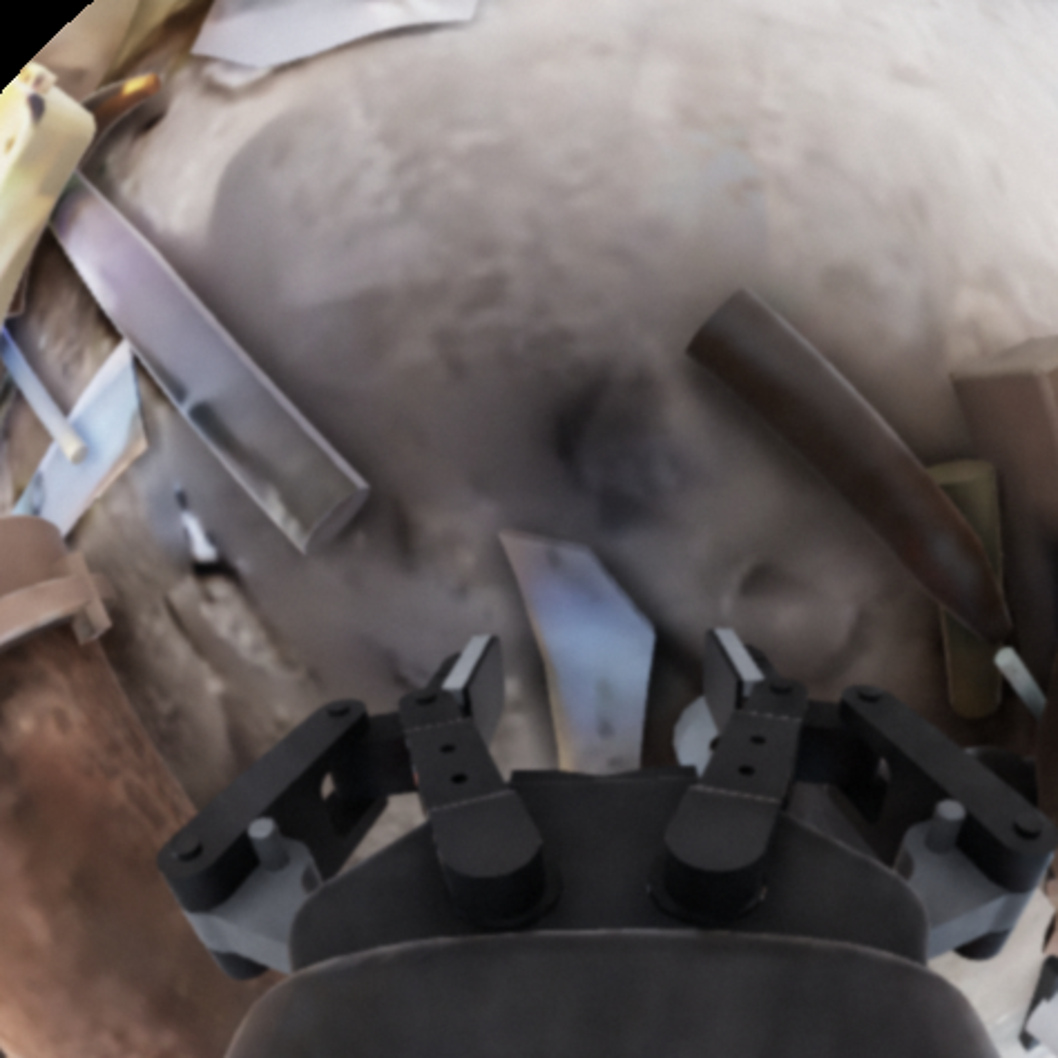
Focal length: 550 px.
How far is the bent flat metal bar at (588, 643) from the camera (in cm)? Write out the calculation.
Real size ≈ 3.3 cm
Edges: (542, 656), (653, 627)
Size in the image = √((653 - 542)² + (656 - 627)²) = 115 px
Depth = focal length · real size / size in the image = 550 · 3.3 / 115 = 15.8 cm
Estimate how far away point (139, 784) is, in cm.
11.8
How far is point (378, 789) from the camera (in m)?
0.107
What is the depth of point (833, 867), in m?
0.063
